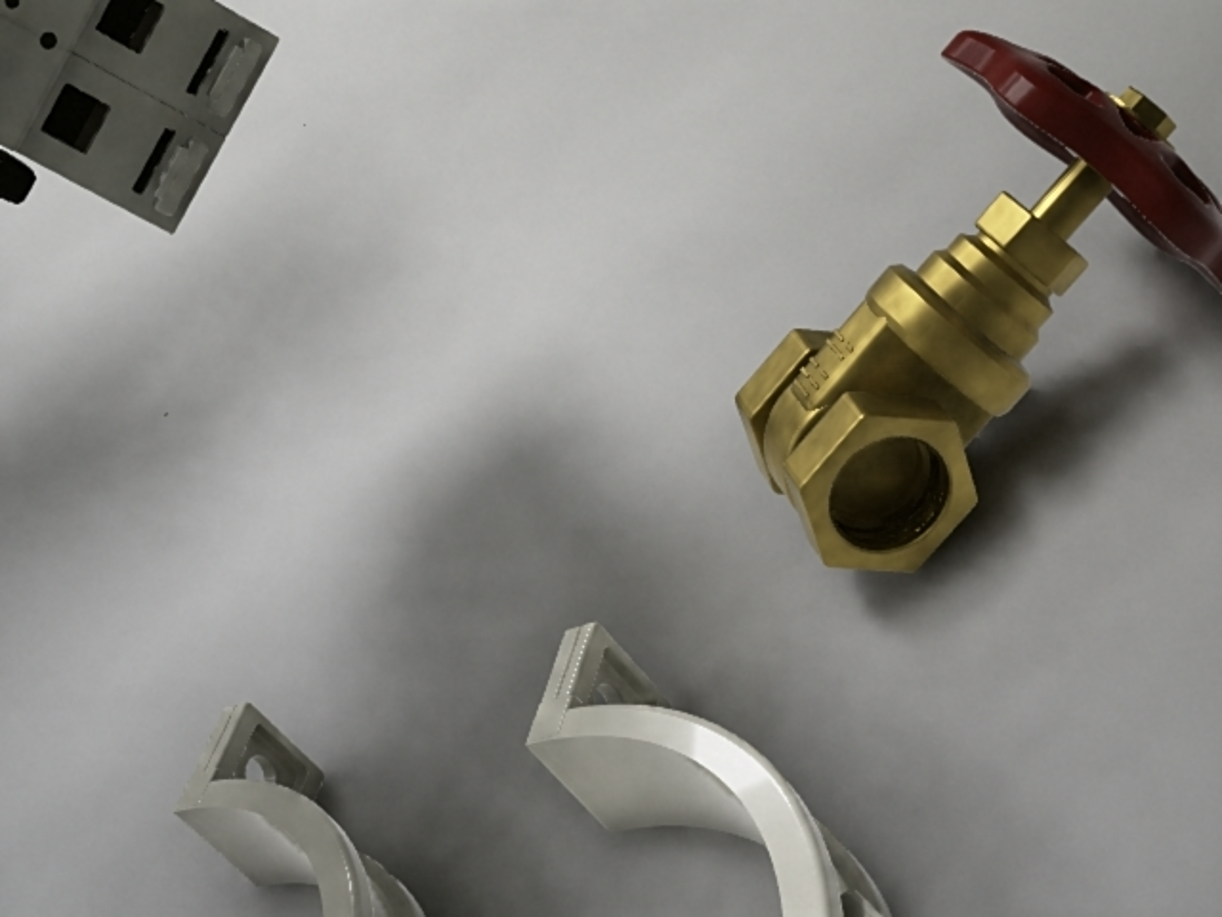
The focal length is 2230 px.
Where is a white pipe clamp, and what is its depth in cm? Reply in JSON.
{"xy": [247, 835], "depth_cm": 34.0}
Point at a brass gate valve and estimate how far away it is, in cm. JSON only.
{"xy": [921, 346], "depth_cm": 29.9}
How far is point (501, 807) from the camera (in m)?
0.328
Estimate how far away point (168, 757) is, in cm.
39.9
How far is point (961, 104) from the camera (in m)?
0.394
